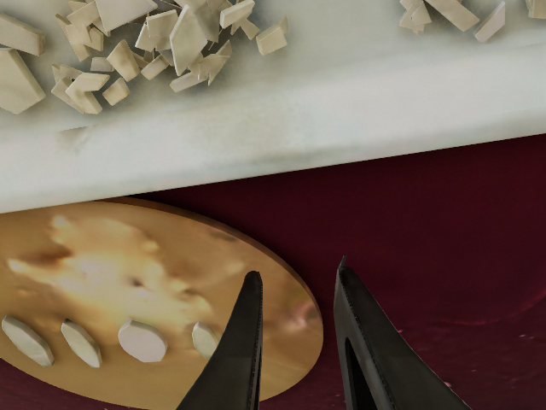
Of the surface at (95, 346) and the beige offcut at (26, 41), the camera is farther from the surface at (95, 346).
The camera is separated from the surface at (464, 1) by 9.7 centimetres.
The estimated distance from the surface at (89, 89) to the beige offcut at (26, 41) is 2.1 centimetres.
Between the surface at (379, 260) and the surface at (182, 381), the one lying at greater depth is the surface at (182, 381).
